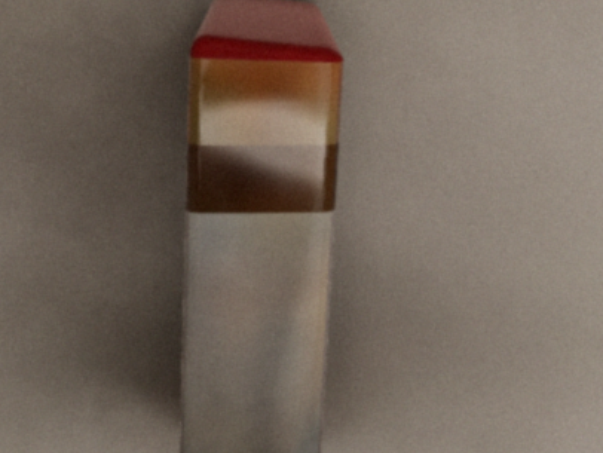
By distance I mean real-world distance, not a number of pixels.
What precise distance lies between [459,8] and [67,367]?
84 mm

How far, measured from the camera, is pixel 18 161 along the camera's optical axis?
0.17 meters

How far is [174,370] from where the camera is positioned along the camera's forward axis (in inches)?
7.21

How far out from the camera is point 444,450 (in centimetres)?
18.8

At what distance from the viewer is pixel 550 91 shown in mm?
170

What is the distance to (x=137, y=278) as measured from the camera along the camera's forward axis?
178 millimetres

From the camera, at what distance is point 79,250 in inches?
6.94

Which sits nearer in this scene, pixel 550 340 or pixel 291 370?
pixel 291 370

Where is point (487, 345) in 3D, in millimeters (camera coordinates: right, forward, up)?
(30, 182, -19)

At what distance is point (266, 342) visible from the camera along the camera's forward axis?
0.13 m

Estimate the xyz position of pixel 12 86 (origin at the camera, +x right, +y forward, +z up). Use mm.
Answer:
(-44, 168, 21)

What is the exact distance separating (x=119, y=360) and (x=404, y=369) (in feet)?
0.15

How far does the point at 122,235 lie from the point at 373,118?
0.142ft

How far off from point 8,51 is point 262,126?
6.3 cm

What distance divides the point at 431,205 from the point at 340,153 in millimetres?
16

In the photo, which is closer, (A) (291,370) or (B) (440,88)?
(A) (291,370)

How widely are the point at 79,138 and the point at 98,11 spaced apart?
2.0 centimetres

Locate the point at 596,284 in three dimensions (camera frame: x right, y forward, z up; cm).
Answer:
(4.6, 17.9, -0.9)

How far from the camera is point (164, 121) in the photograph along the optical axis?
0.17 meters

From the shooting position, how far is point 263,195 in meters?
0.12
